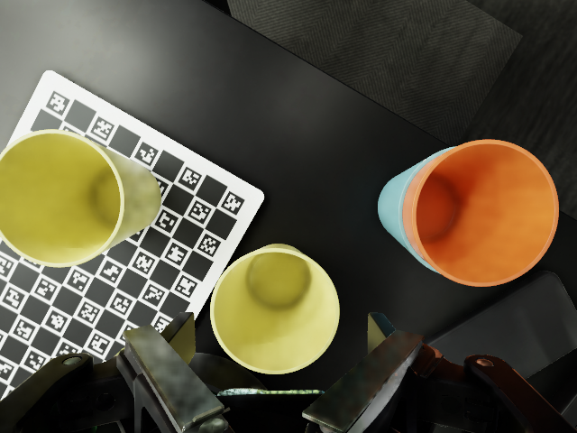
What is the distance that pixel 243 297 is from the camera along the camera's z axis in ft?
0.83

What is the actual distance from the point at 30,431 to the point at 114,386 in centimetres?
2.6

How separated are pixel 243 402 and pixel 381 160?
22.1cm

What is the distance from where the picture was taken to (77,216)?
0.24 metres

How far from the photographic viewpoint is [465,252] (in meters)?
0.21

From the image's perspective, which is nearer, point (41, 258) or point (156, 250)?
point (41, 258)

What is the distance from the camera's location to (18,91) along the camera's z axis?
260 millimetres

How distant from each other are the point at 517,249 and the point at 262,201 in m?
0.18

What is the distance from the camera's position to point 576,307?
27.6 cm

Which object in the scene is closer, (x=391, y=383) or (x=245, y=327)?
(x=391, y=383)

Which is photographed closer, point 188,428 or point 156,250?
point 188,428

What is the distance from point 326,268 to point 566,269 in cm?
20.5

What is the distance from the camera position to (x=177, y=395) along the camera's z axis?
76mm

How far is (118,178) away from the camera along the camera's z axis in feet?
0.59

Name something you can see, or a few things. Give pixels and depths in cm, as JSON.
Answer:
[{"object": "orange cup", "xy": [469, 210], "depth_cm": 23.3}, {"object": "light blue cup", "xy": [394, 216], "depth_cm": 20.0}, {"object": "yellow cup", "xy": [268, 296], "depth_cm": 27.1}]

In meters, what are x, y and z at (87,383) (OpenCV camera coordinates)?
(-0.065, 0.054, 0.103)

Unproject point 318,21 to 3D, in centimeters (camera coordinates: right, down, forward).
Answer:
(9.1, -59.0, 96.6)

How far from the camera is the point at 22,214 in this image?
0.20m
